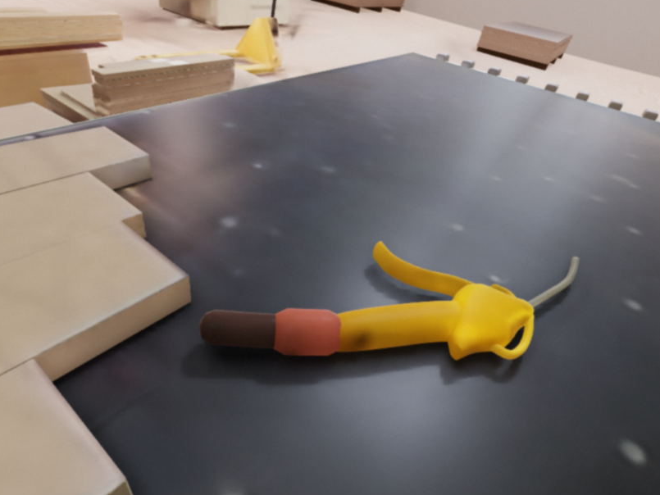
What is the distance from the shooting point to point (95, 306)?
0.612 ft

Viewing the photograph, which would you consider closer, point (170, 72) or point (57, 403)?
point (57, 403)

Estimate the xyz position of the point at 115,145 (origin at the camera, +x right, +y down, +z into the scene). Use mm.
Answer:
(-180, -85, 323)

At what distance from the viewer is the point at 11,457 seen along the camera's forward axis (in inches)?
5.08

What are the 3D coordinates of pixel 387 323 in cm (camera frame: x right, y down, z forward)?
(3.2, 4.2, 21.1)

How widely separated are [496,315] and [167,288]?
0.190 m

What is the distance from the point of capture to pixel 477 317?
8.95 inches

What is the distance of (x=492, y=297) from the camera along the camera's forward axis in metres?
0.245

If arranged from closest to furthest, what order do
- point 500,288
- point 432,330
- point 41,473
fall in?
point 41,473
point 432,330
point 500,288

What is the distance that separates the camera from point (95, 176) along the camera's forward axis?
0.291m

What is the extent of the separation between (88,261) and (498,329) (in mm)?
236

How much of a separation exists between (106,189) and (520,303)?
29.0 centimetres

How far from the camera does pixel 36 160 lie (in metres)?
0.285

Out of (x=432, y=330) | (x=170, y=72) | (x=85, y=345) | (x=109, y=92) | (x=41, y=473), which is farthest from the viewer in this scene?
(x=170, y=72)

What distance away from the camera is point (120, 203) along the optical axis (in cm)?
25.9

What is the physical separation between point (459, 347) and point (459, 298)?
0.122ft

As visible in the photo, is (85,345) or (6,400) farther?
(85,345)

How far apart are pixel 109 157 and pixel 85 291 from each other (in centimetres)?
15.4

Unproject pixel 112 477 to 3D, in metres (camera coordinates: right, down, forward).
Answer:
(-0.076, 0.081, 0.130)

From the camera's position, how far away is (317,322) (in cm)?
19.8

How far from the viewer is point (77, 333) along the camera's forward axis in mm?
173

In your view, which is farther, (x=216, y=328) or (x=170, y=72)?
(x=170, y=72)

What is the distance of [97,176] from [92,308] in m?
0.149
